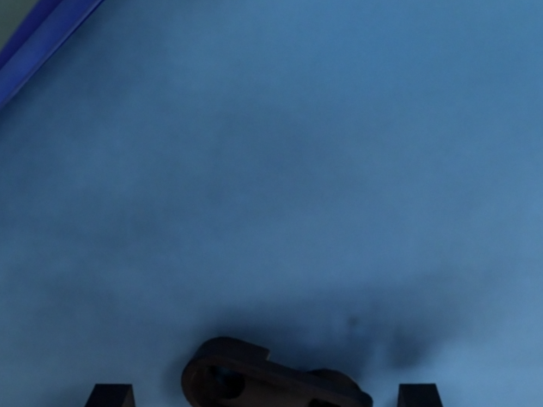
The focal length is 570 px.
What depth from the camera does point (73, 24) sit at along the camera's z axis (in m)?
0.059

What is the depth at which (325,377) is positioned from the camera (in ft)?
0.449

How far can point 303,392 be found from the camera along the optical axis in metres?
0.131

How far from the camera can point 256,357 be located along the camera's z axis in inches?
5.35

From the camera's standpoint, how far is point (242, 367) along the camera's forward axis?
0.437 feet

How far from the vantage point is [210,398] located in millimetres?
144

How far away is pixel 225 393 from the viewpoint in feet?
0.475

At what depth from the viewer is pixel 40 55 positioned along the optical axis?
2.34 inches

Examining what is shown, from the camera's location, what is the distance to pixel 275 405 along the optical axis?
0.139m
